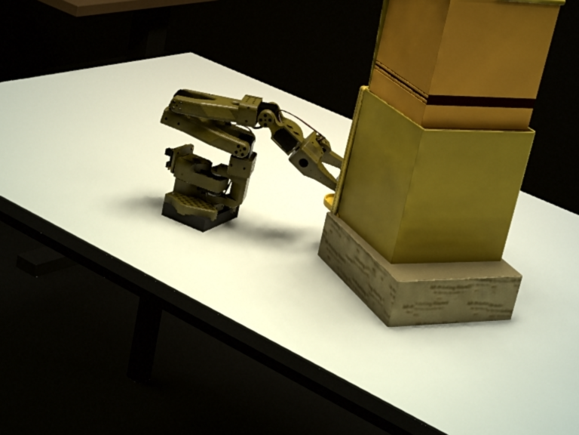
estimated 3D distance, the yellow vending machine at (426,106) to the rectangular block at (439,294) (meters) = 0.3
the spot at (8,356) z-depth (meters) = 3.3
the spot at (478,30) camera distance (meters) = 2.0
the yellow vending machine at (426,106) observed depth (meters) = 2.0
